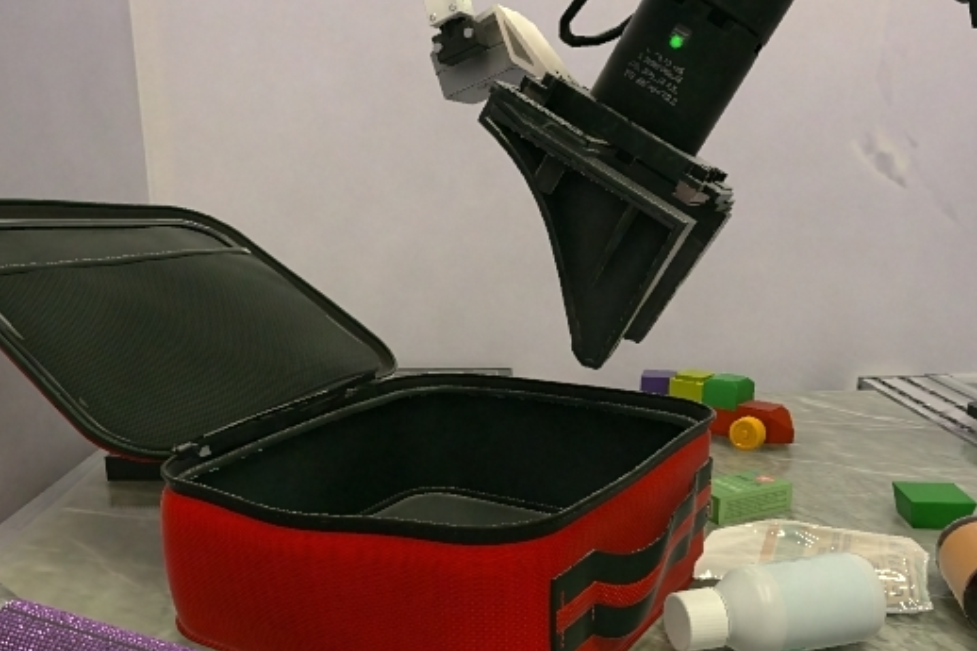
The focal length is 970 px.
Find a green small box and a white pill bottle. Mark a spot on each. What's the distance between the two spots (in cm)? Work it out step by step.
Green small box: at (727, 495), depth ~ 63.6 cm
White pill bottle: at (776, 604), depth ~ 44.9 cm
Offset across the image ~ 5.0 cm
Depth offset = 63.6 - 44.9 = 18.7 cm
Straight-line distance = sqrt(offset across the image**2 + depth offset**2) = sqrt(5.0**2 + 18.7**2) = 19.4 cm
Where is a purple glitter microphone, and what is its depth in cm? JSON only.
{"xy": [14, 648], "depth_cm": 43.0}
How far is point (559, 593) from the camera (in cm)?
39.9
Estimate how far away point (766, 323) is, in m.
1.04
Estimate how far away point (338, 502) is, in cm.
62.3
